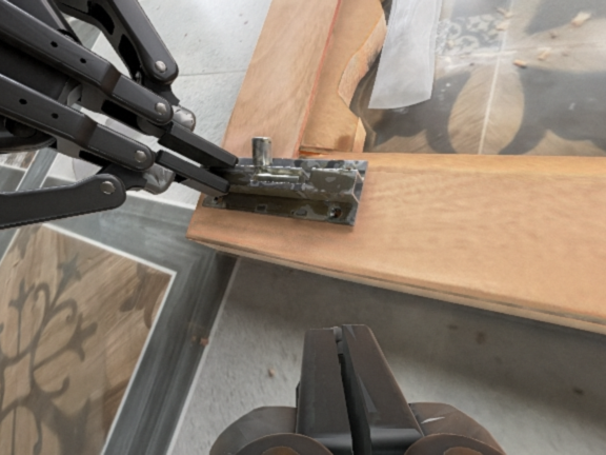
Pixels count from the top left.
For the metal tower bolt located at column 291, row 180 and the whitish plastic scrap located at column 402, row 84, which is farther from the camera?
Of the metal tower bolt located at column 291, row 180 and the whitish plastic scrap located at column 402, row 84, the more distant from the viewpoint is the whitish plastic scrap.
Determine the distance from the whitish plastic scrap located at column 402, row 84 to the metal tower bolt located at column 291, row 180. (in m)
The whitish plastic scrap located at column 402, row 84 and the metal tower bolt located at column 291, row 180 are 0.094 metres apart.
I want to know how far the spot at column 108, row 63 is from the camera. (in m)
The z-distance from the camera to the spot at column 108, row 63 is 0.125 metres.
In three-dimensional space, how far apart are the spot at column 508, row 300 and the spot at column 108, row 63? (in m)
The estimated distance from the spot at column 108, row 63 to the spot at column 508, row 300 is 0.180 metres.
